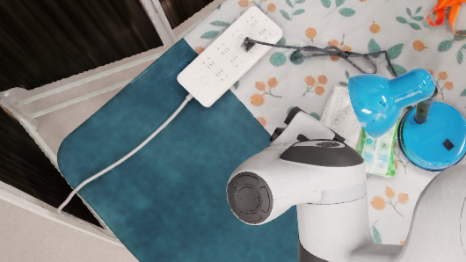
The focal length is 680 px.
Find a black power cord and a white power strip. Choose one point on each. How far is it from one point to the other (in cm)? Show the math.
Black power cord: at (358, 54), depth ≈ 140.8 cm
White power strip: at (199, 73), depth ≈ 139.4 cm
Gap across the image ≈ 33.1 cm
Depth gap = 140.8 − 139.4 = 1.4 cm
Straight-line distance = √(gap across the image² + depth gap²) = √(33.1² + 1.4²) = 33.1 cm
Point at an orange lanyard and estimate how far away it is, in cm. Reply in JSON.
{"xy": [445, 3], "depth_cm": 145.2}
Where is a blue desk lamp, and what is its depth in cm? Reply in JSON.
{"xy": [375, 102], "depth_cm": 114.0}
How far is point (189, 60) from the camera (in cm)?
143.5
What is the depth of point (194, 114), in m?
1.404
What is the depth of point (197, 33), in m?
1.450
